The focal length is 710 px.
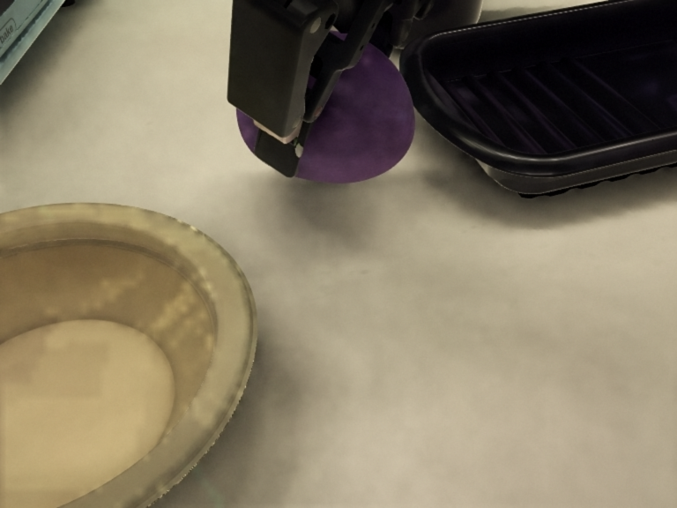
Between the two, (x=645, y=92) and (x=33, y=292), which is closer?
(x=33, y=292)

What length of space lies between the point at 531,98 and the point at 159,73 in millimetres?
236

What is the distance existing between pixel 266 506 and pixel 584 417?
11.8 centimetres

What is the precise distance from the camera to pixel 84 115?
42.5cm

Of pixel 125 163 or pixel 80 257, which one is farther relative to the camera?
pixel 125 163

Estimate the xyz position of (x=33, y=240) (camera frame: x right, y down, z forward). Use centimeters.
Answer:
(-12.6, -0.6, 29.3)

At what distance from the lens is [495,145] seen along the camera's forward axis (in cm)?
33.7

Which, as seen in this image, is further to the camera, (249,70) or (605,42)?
(605,42)

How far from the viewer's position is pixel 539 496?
23.6 centimetres

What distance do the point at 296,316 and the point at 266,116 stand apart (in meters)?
0.087

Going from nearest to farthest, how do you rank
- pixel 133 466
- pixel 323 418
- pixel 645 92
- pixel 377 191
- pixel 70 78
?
pixel 133 466, pixel 323 418, pixel 377 191, pixel 645 92, pixel 70 78

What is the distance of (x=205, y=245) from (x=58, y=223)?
6.5cm

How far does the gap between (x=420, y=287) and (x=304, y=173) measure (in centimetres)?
7.1

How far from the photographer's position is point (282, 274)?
12.55 inches

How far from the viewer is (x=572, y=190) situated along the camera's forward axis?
1.179 ft

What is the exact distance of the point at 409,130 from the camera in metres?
0.309

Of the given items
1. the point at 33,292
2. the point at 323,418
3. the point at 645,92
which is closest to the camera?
the point at 323,418

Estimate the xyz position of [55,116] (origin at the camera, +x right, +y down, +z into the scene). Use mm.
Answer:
(-169, -82, 425)

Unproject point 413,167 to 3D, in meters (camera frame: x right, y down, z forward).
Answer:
(0.040, -0.046, 0.378)

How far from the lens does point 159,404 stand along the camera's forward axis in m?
0.266

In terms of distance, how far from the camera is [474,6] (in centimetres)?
47.0

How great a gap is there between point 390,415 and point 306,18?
14.2 cm

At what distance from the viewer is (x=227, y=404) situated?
0.222 meters
